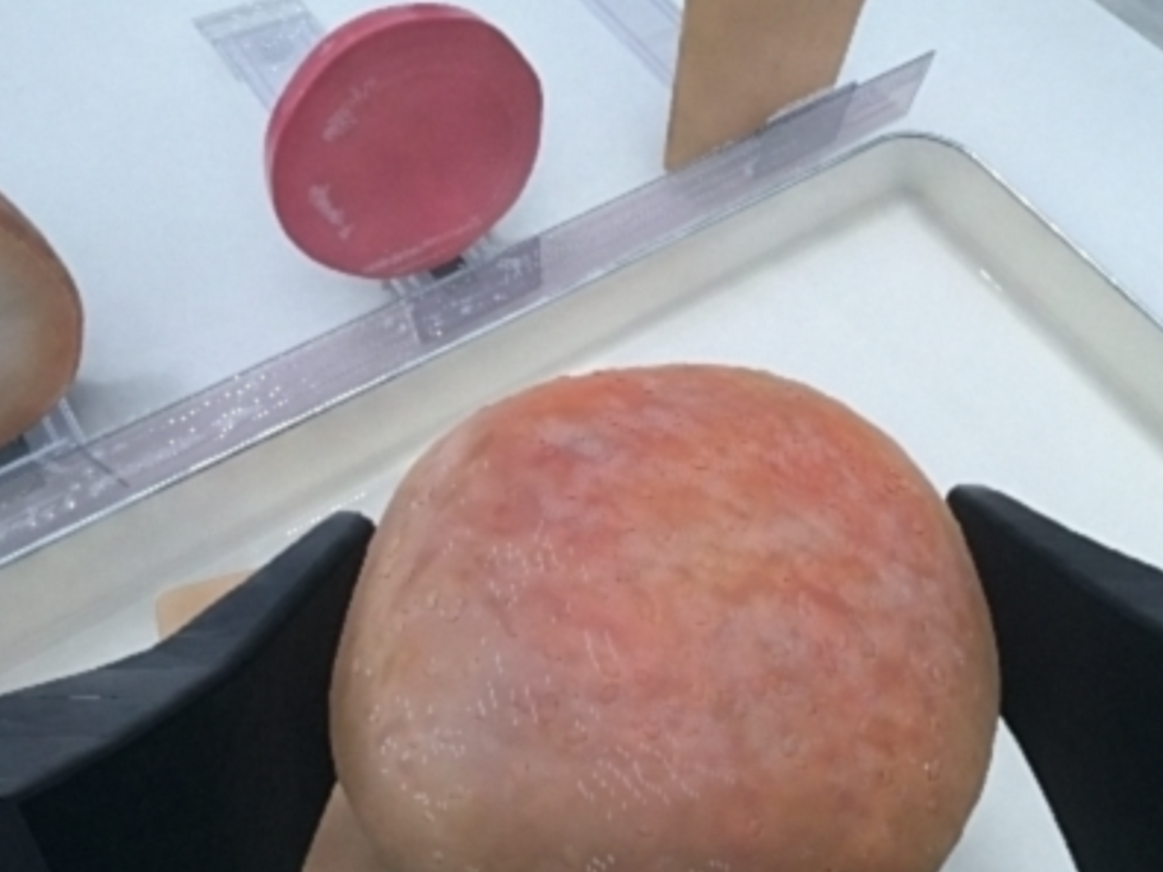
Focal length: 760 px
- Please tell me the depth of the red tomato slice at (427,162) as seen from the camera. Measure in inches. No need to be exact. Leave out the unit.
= 8
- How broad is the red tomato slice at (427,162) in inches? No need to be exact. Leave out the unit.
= 3
